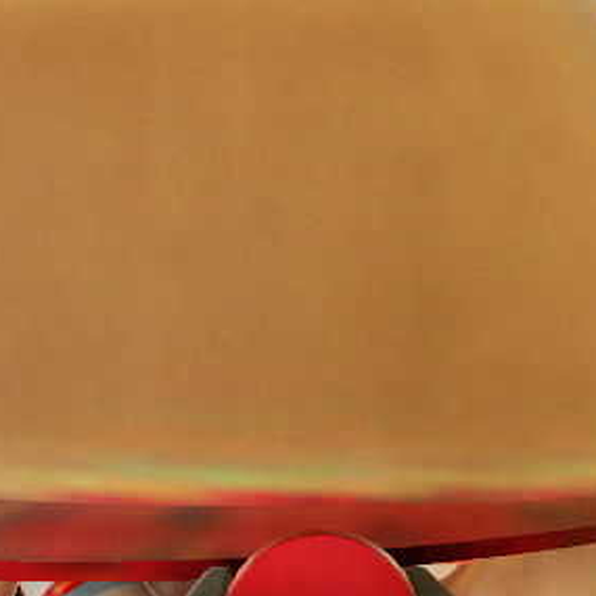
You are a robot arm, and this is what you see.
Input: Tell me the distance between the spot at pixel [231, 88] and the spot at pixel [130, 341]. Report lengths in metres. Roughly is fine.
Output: 0.04
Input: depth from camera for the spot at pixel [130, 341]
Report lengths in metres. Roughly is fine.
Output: 0.08
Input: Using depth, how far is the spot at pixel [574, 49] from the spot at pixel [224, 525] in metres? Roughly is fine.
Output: 0.10
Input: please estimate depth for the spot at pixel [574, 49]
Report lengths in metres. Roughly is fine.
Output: 0.10
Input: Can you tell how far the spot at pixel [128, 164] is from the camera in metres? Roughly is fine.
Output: 0.08
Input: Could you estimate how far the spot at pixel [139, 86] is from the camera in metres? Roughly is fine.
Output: 0.09
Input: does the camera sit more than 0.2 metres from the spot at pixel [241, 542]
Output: No.
